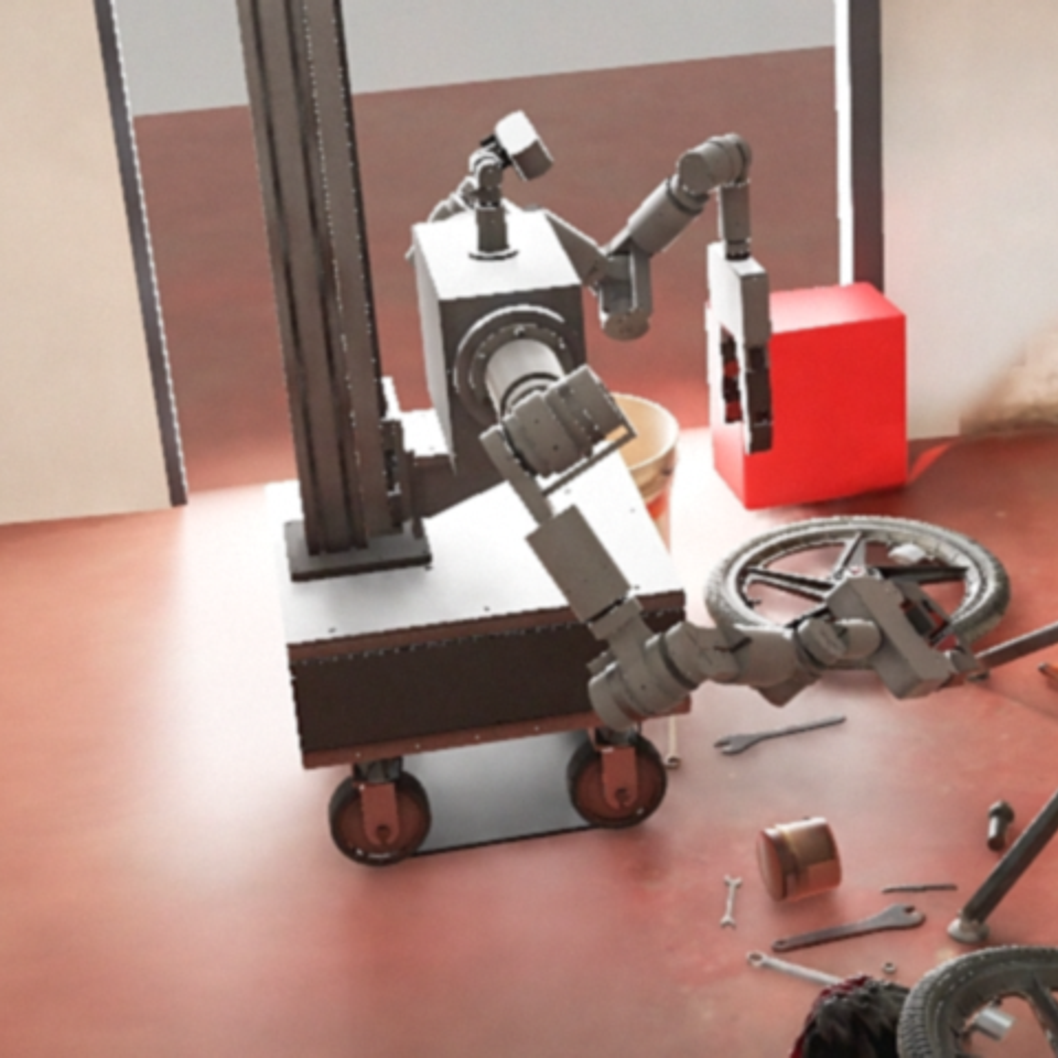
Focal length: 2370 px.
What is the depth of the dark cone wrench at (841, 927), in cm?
314.9
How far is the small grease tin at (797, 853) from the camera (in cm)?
305.2
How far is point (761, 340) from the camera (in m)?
3.603
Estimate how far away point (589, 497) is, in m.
3.342
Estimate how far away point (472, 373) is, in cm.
293.8
